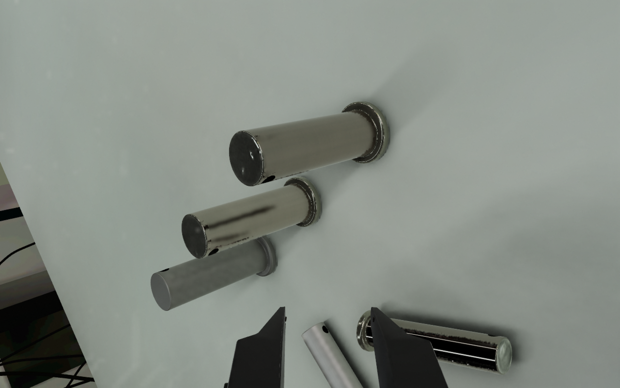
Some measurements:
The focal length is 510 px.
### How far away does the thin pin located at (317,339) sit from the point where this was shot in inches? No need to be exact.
10 inches or so.

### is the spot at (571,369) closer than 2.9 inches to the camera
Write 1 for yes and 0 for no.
0

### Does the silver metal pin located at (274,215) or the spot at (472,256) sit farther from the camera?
The silver metal pin located at (274,215) is deeper.

